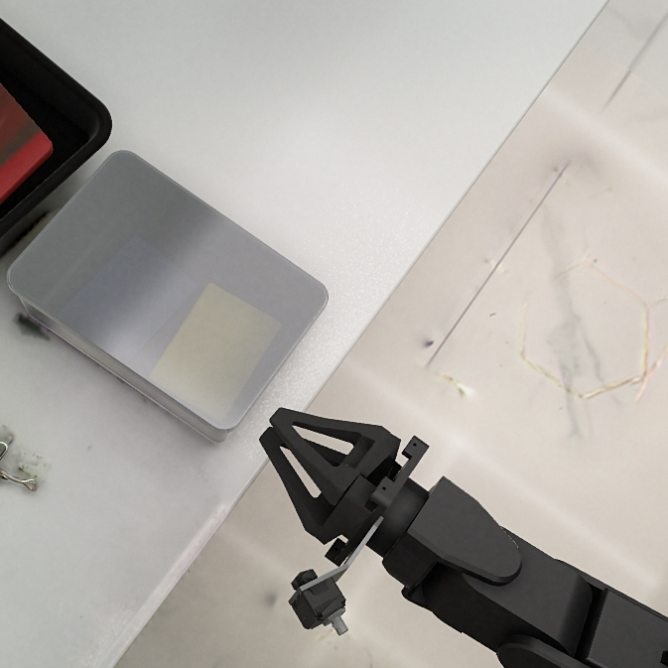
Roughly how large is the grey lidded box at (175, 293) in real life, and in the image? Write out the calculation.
Physical span ≈ 20.3 cm
Edge pixels: (58, 212), (281, 367)
Apparent span = √((281 − 58)² + (367 − 212)²) = 272 px
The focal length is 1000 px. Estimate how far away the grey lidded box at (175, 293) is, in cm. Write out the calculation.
Depth = focal length × physical span ÷ apparent span = 1000 × 20.3 ÷ 272 = 74.6 cm
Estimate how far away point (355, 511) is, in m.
0.672
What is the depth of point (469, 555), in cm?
67.1
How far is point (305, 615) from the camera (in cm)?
64.5
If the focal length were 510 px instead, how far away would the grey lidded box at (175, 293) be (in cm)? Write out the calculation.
Depth = focal length × physical span ÷ apparent span = 510 × 20.3 ÷ 272 = 38.1 cm
